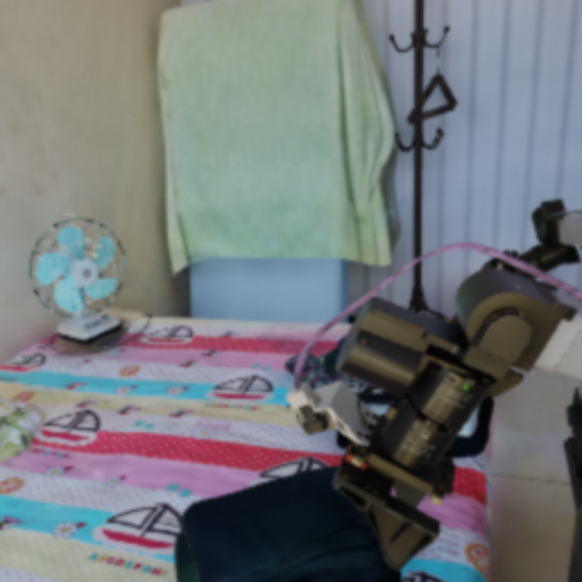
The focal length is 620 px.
In camera coordinates, pixel (x=73, y=60) has a depth of 2.39 meters.
From where the picture was taken, pixel (x=354, y=515) is about 0.93 meters away.
Between pixel (x=343, y=32) and pixel (x=411, y=490), the one closer to the camera is pixel (x=411, y=490).
In this photo, of pixel (x=39, y=127) and pixel (x=112, y=542), the more distant one is pixel (x=39, y=127).
From the lens, pixel (x=16, y=252) is about 2.07 meters away.
Pixel (x=343, y=32) and pixel (x=411, y=490) are 2.39 meters apart.
